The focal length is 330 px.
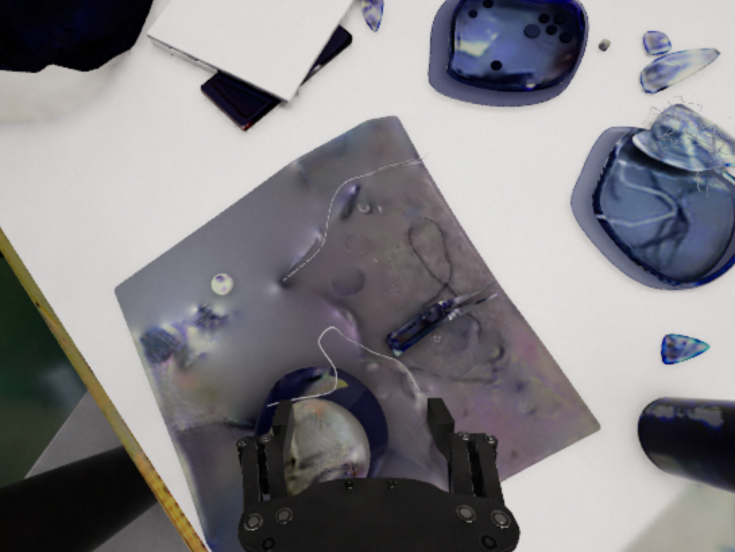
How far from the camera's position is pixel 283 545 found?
0.089m

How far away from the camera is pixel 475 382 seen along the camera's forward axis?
299mm

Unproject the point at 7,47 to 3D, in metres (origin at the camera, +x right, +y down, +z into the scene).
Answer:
(-0.330, -0.203, 0.275)

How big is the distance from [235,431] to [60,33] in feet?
1.295

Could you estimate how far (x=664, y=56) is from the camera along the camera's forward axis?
437 millimetres

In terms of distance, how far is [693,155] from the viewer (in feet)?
1.252

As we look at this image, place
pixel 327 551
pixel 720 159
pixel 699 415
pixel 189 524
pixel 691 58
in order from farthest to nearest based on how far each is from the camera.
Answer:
pixel 691 58
pixel 720 159
pixel 699 415
pixel 189 524
pixel 327 551

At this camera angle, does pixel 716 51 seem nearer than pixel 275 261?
No

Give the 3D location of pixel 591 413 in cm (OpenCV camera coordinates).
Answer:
(18.6, 12.5, 30.5)

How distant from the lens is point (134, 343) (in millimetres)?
265

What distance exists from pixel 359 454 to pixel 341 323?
119 mm

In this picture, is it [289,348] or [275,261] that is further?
[275,261]

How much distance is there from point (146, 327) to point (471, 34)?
1.519 feet

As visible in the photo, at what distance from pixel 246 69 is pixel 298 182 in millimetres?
136

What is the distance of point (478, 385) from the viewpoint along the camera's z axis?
0.980 ft

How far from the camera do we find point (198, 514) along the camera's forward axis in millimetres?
231

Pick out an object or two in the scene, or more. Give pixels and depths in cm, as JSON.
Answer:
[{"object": "streaked blue-grey tray", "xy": [696, 234], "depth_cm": 37.4}, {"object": "dark bottle", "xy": [707, 450], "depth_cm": 25.6}, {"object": "dark blue tray", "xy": [472, 45], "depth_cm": 41.6}]

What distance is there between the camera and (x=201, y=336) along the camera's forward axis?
0.906 ft
